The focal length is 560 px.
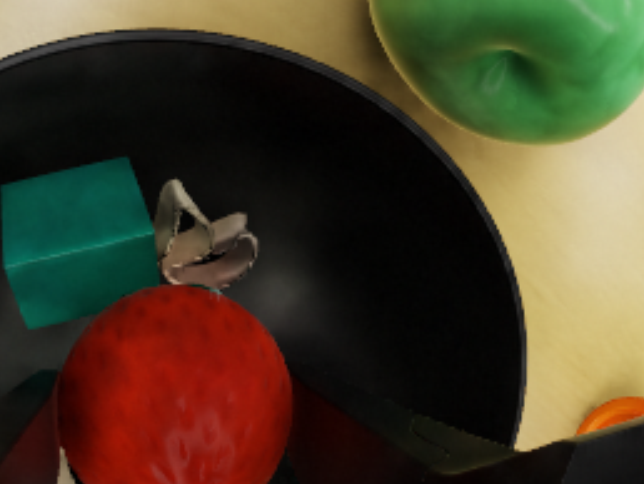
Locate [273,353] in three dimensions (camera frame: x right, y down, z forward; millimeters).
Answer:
(-8, 20, 99)

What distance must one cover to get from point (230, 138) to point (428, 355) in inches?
3.10

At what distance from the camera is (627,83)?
0.372ft

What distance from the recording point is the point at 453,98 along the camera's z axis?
13.5cm

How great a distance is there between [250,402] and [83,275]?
52mm

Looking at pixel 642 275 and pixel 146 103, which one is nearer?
pixel 146 103

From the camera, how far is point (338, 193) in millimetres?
144

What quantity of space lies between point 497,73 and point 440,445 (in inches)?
3.59

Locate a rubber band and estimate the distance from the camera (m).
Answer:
(228, 268), 0.155 m

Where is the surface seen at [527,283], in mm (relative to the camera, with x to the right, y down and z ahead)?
(77, 14, 202)

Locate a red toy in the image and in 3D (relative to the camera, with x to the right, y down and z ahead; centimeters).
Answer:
[205, 367], at (-1.8, 2.0, 8.7)

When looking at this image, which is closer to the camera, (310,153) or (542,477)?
(542,477)

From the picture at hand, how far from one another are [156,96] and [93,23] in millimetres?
46

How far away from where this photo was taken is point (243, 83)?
112 mm

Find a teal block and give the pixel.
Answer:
[51,223]

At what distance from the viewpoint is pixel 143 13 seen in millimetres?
145

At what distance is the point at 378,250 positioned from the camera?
0.497ft

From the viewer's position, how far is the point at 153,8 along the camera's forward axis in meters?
0.146

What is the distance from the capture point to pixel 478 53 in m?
0.123
